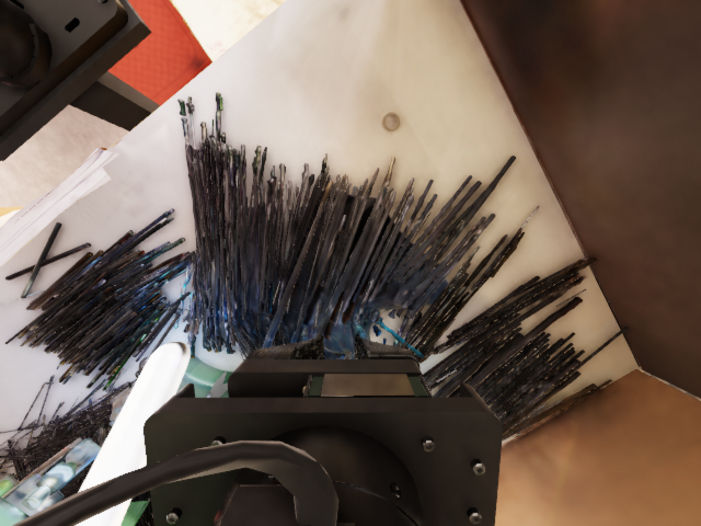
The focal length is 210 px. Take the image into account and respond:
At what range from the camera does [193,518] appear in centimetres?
6.4

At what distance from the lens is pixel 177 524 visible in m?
0.064

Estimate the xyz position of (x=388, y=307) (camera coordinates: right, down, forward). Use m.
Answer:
(0.045, 0.053, 0.256)

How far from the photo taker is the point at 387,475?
5.3 centimetres

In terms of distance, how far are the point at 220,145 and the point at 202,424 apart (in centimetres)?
24.2

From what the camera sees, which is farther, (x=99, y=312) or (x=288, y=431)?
(x=99, y=312)

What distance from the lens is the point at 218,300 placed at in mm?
245

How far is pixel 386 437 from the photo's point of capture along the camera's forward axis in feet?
0.200

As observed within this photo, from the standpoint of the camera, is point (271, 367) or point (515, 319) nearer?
point (271, 367)

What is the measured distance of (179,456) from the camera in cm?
2.2

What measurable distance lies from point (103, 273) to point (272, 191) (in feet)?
0.655

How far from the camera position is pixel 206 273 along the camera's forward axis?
0.236m

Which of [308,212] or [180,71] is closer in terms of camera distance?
[308,212]

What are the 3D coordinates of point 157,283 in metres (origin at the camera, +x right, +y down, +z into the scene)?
(-0.208, 0.022, 0.230)

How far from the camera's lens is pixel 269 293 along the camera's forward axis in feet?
0.800

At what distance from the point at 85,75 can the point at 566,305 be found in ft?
1.915

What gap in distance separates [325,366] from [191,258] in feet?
0.769
